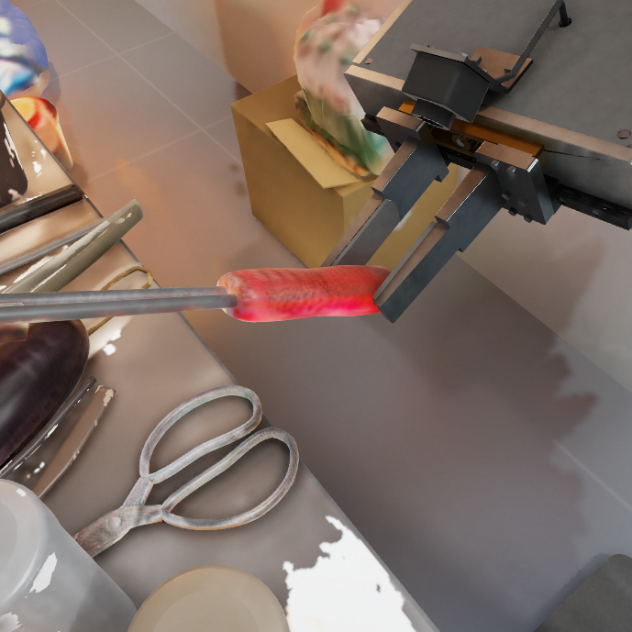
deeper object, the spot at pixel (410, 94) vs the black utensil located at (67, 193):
The black utensil located at (67, 193)
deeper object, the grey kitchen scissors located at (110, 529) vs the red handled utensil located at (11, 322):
The grey kitchen scissors
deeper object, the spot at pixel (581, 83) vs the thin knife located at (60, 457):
The thin knife located at (60, 457)
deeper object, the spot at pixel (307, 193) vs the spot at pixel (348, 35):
The spot at pixel (307, 193)
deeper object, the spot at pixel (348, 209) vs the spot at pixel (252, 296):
The spot at pixel (348, 209)
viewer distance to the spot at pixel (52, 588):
26.1 cm
